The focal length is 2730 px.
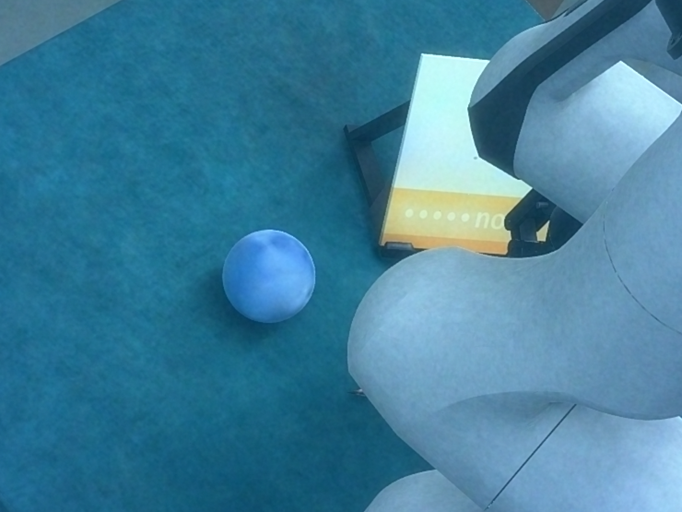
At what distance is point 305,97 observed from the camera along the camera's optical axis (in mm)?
2113

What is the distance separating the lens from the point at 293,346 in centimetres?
194.8

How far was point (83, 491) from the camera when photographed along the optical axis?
179.2 centimetres

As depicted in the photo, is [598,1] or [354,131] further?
[354,131]

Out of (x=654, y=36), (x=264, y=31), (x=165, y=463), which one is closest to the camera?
(x=654, y=36)

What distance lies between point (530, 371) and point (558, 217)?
1.442ft

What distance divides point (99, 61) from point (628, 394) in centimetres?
77.6

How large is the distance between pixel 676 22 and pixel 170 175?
76.0cm

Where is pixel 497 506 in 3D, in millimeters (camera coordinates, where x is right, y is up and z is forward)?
(85, -136, 1481)

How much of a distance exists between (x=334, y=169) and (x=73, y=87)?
0.690 feet

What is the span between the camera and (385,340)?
1.476 m

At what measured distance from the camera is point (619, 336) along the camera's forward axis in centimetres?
134.5

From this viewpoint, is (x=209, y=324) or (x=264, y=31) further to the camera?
(x=264, y=31)

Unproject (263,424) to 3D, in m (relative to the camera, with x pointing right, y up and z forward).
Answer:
(-0.054, -0.117, 1.891)

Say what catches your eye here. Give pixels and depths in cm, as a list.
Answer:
- blue ball (256, 278): 190.1 cm

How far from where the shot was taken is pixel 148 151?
6.582 feet

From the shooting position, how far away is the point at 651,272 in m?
1.310

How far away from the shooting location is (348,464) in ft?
6.241
